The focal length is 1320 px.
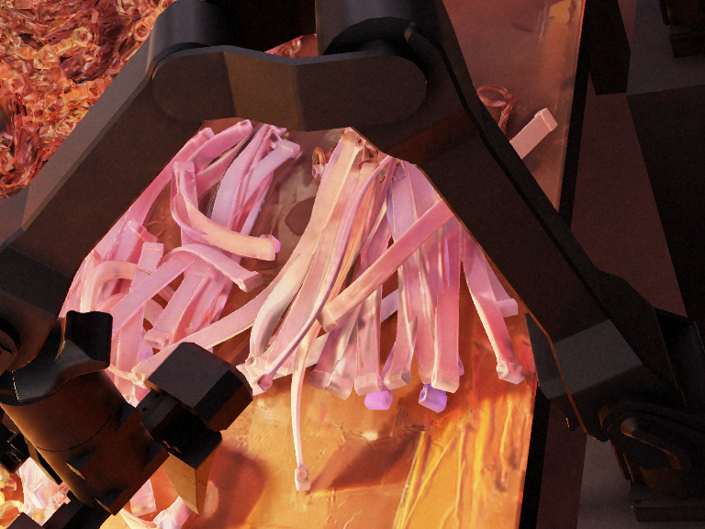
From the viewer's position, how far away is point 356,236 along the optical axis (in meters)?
1.017

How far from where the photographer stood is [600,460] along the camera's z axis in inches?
33.90

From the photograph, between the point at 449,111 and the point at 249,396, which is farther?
the point at 249,396

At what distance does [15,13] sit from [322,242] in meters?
0.500

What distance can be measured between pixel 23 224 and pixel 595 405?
12.49 inches

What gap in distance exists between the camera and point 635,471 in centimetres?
80.0

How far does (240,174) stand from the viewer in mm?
1186

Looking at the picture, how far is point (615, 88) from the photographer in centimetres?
226.3

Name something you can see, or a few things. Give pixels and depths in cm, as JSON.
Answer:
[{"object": "pink strap", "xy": [340, 253], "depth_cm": 100.1}]

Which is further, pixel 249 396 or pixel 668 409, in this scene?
pixel 249 396

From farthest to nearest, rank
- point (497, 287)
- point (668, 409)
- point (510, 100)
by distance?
point (510, 100), point (497, 287), point (668, 409)

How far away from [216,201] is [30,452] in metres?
0.412

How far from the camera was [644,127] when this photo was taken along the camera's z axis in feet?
3.704

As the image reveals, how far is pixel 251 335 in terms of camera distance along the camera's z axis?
3.323ft

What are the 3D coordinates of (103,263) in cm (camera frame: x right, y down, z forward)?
(-20.9, -0.1, 110.7)

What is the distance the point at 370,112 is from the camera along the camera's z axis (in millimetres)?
572

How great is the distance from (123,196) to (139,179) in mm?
14

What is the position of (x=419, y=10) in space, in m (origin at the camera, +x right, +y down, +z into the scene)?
(0.029, -0.109, 0.566)
